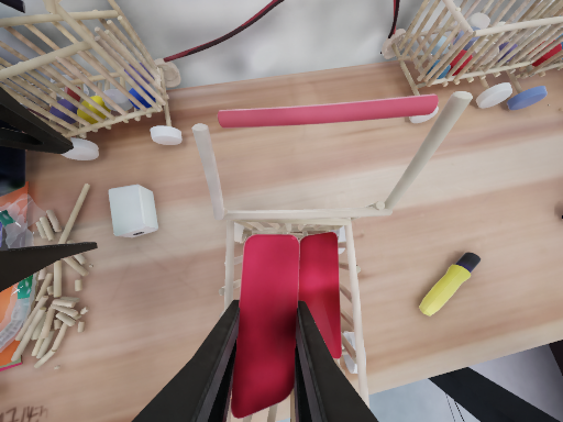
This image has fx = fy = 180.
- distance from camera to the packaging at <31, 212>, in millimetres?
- 195 mm
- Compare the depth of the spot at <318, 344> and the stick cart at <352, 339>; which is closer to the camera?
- the spot at <318, 344>
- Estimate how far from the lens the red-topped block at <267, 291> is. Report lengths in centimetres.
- 8.4 cm
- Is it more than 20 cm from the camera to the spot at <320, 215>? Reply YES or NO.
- NO
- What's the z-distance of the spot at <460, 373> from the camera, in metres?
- 0.312 m
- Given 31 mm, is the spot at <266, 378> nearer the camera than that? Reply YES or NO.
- NO
